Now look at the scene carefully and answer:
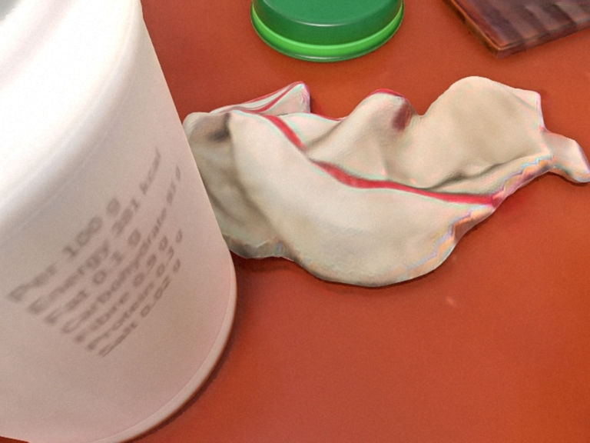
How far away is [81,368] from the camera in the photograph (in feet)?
0.428

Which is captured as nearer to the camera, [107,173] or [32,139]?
[32,139]

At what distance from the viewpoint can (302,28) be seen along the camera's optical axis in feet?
0.999

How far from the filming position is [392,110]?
25.0cm

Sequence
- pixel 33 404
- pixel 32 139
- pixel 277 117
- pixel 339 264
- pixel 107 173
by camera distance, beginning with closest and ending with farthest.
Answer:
pixel 32 139 → pixel 107 173 → pixel 33 404 → pixel 339 264 → pixel 277 117

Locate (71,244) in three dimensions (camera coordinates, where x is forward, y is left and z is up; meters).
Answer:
(0.099, 0.045, -0.005)

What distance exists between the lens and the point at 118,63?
0.094m

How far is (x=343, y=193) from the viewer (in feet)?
0.790

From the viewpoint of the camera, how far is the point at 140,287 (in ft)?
0.426

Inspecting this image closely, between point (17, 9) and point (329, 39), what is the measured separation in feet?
0.818

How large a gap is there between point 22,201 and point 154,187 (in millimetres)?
40

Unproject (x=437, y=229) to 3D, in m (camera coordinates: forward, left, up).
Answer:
(0.233, -0.068, -0.004)

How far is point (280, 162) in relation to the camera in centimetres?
24.0

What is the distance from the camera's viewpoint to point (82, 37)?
0.086 meters

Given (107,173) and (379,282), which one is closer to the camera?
(107,173)

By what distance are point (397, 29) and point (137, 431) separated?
28.7 centimetres
